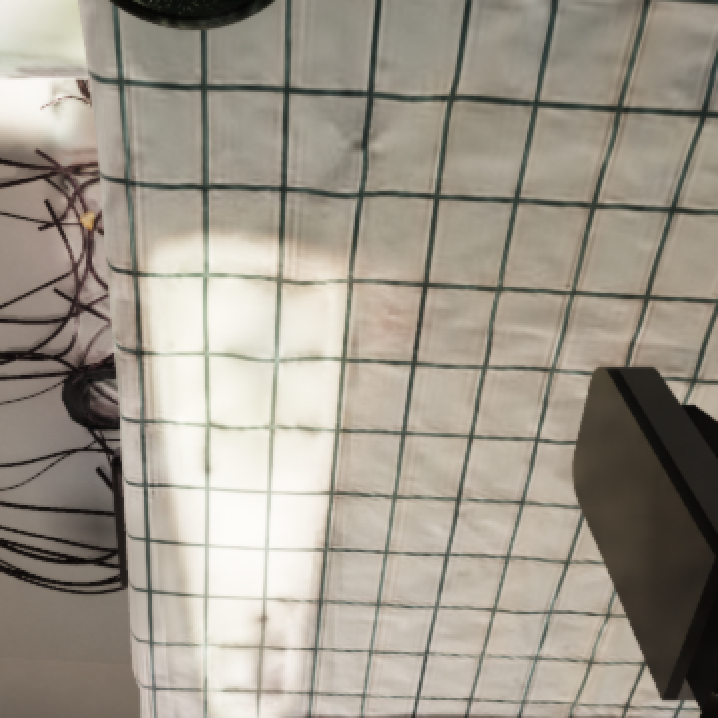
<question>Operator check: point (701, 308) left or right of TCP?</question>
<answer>right</answer>
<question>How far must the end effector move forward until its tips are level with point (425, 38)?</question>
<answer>28 centimetres</answer>
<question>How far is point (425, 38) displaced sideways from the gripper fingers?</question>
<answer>right: 6 centimetres</answer>
